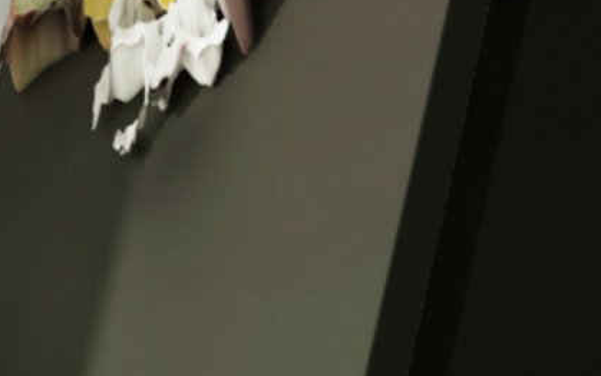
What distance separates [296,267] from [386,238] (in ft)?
0.329

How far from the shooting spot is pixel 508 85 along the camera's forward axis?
2.885m

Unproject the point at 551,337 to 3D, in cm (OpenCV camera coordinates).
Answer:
(16.5, 9.8, 287.5)

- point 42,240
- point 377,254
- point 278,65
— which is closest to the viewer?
point 377,254

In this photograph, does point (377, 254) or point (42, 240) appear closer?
point (377, 254)

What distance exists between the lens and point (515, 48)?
2893mm

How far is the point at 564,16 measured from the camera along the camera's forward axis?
2.921 meters

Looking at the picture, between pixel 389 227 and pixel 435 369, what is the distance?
101mm

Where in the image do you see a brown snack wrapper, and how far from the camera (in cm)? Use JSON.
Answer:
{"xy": [56, 2], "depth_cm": 320.6}

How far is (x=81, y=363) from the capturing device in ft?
10.040

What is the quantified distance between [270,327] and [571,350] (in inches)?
7.85

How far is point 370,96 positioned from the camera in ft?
9.403

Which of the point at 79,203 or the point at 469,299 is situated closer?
the point at 469,299

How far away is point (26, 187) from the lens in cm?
322.8

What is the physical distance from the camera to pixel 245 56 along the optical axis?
302.5cm

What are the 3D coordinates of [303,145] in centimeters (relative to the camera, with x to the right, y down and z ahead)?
(0.2, -2.8, 291.5)

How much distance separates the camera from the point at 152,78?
120.72 inches

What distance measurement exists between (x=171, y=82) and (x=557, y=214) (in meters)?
0.320
